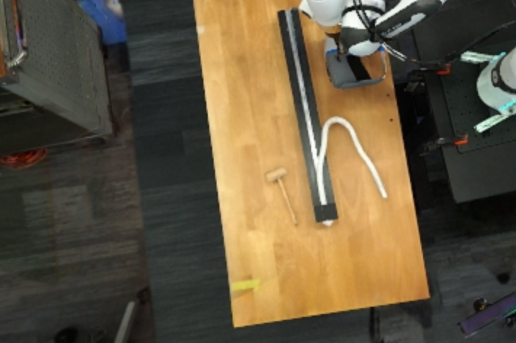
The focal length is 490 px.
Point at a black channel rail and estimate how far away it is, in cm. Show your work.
Pixel: (295, 63)
Edges: (286, 10), (327, 225)
Size in the image = √((327 − 286)² + (225 − 10)²) = 219 px
Physical size ≈ 68.4 cm
Depth = focal length × physical size / size in the image = 490 × 68.4 / 219 = 153.0 cm
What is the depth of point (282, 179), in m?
1.51
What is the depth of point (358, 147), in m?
1.50
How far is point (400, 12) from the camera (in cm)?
97.7
